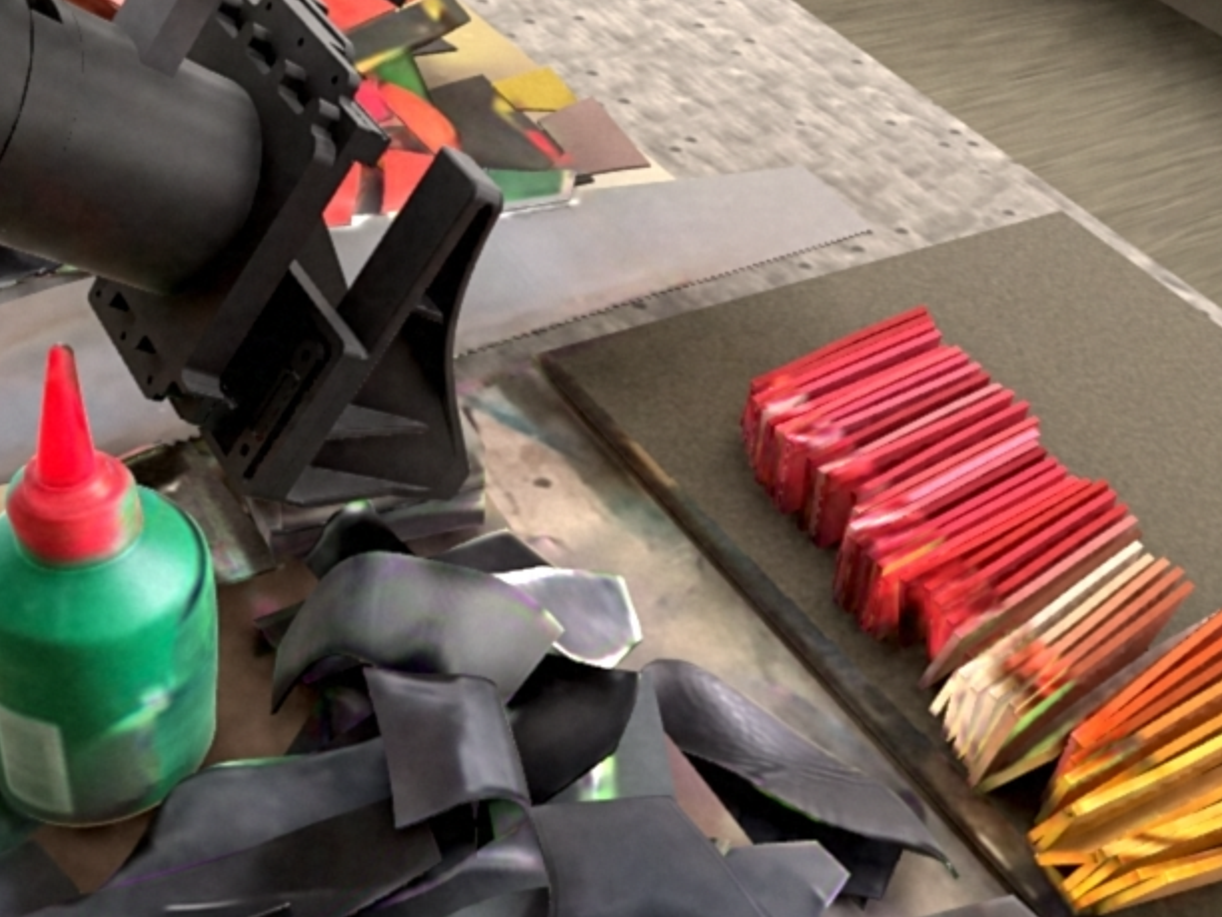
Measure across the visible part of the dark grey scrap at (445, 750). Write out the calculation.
Physical size ≈ 3.1 cm
Endpoints: (387, 763), (512, 737)
Apparent size = √((512 - 387)² + (763 - 737)²) = 128 px
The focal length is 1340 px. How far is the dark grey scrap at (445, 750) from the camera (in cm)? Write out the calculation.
Depth = focal length × physical size / apparent size = 1340 × 3.1 / 128 = 32.5 cm
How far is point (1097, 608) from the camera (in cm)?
45.1
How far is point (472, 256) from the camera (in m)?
0.330
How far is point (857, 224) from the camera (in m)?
0.579
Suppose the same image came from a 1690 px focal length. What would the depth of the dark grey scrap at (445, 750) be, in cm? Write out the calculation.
Depth = focal length × physical size / apparent size = 1690 × 3.1 / 128 = 40.9 cm
